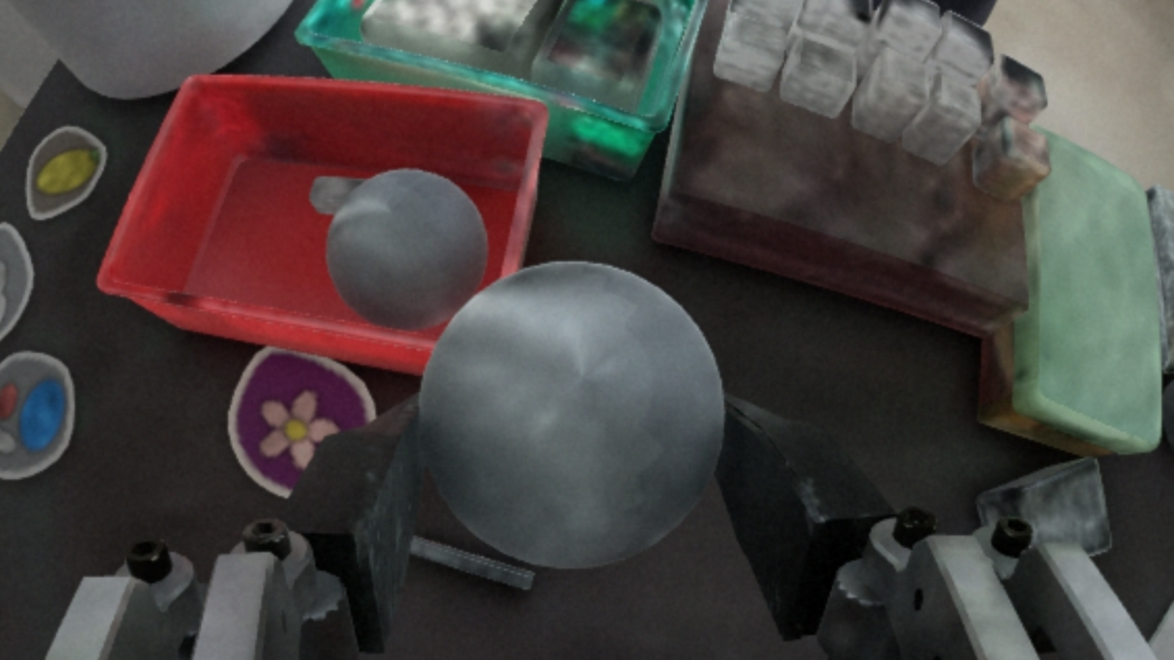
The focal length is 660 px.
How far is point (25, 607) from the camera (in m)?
0.216
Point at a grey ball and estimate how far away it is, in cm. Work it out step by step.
Location: (401, 266)
Edges: (325, 251), (486, 251)
Apparent size = 486 − 325 = 161 px
Physical size ≈ 5.2 cm
Distance = focal length × physical size ÷ apparent size = 660 × 5.2 ÷ 161 = 21.3 cm
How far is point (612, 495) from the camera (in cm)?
9.5
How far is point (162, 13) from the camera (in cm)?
23.2
